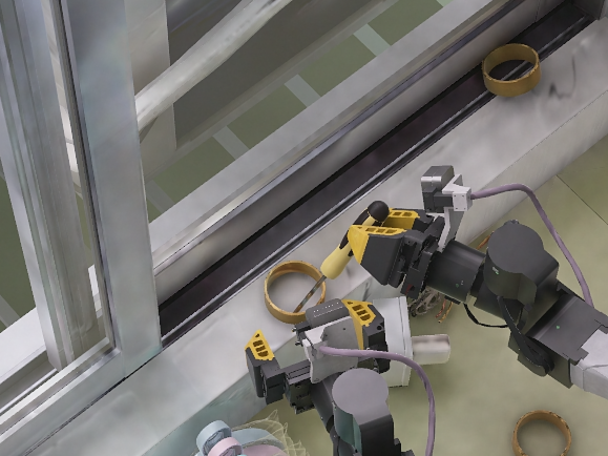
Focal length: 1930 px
Depth estimate for the tan tape roll @ (503, 56), please. Use a full sentence. Along the camera's viewing axis, the tan tape roll @ (503, 56) is 2.32 m out.
Depth to the yellow screwdriver @ (339, 261), please. Use a full sentence. The yellow screwdriver @ (339, 261) appears at a camera distance of 2.08 m.
distance from the yellow screwdriver @ (339, 261) to the tan tape roll @ (503, 56)? Use a full sentence. Between the yellow screwdriver @ (339, 261) and the tan tape roll @ (503, 56), the distance is 0.40 m.
How far away from the viewer does the surface at (310, 287) sit? Use a full sentence. The distance between the lens and the surface at (310, 287) is 2.17 m.
If I'm looking through this camera, how far away is the tape core @ (517, 448)? Use a full sentence. In camera coordinates, the tape core @ (517, 448) has a depth of 2.20 m.
How far does the surface at (446, 149) lie from the point of view of this shot? Use a full sentence. The depth of the surface at (446, 149) is 2.26 m.
